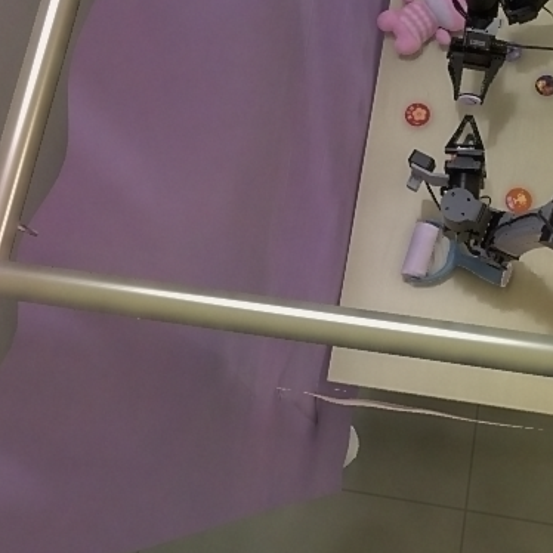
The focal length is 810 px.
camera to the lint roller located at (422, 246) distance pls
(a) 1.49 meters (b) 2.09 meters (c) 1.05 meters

a

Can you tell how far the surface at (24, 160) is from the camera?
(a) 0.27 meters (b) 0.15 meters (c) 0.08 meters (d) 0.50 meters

d

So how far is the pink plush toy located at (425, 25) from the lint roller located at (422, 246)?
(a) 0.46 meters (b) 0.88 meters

a

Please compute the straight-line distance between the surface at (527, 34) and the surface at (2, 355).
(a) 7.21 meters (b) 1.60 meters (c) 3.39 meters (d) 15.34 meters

b

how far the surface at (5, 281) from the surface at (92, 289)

0.05 meters

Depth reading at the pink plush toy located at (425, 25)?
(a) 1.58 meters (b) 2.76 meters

a

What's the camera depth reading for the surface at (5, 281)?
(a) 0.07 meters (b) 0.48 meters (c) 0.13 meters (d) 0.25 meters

b

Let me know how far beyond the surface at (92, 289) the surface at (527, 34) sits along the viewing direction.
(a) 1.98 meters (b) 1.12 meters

b

